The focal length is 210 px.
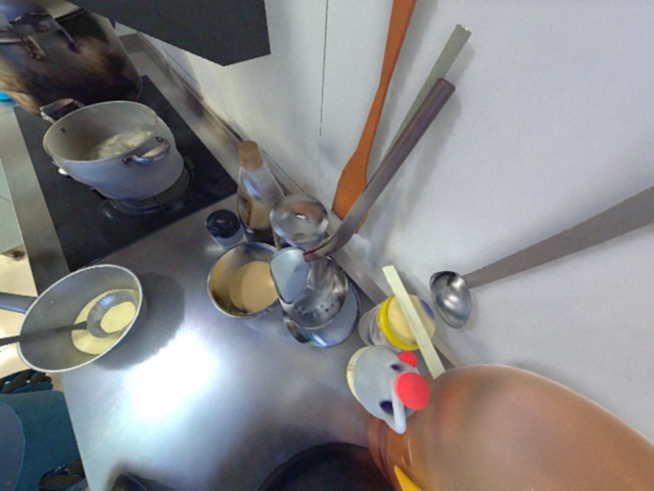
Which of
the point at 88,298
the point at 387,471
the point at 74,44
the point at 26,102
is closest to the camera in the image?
the point at 387,471

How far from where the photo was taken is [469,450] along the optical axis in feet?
0.56

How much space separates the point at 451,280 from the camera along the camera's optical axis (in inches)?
10.21

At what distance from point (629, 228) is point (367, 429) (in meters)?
0.43

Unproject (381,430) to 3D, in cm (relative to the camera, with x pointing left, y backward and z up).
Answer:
(-8.3, -32.4, -28.0)

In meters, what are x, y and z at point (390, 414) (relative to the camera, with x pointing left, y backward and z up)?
(-0.079, -0.263, -0.208)

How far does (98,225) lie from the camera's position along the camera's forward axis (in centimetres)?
51.8

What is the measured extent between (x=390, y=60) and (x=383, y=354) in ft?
1.09

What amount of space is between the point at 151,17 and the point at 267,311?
40.5cm

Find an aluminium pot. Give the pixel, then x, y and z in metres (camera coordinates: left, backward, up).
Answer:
[125,146], at (0.501, -0.530, 0.245)

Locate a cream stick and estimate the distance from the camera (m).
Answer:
[391, 279], 0.329 m

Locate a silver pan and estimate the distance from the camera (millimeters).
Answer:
(81,347), 390 millimeters

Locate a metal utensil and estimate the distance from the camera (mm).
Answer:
[297, 274], 347 mm

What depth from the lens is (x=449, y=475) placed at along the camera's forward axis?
183 millimetres

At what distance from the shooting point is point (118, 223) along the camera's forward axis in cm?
52.4

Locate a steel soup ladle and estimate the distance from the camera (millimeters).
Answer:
(450,286), 259 millimeters

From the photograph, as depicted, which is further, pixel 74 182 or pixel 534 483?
pixel 74 182

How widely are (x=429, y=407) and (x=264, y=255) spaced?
393 mm

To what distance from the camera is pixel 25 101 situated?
0.55 m

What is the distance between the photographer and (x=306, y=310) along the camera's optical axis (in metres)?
0.36

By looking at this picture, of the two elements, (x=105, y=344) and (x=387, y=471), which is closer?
(x=387, y=471)

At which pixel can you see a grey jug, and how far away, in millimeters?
(372, 376), 277 millimeters

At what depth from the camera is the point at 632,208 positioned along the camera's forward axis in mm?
124
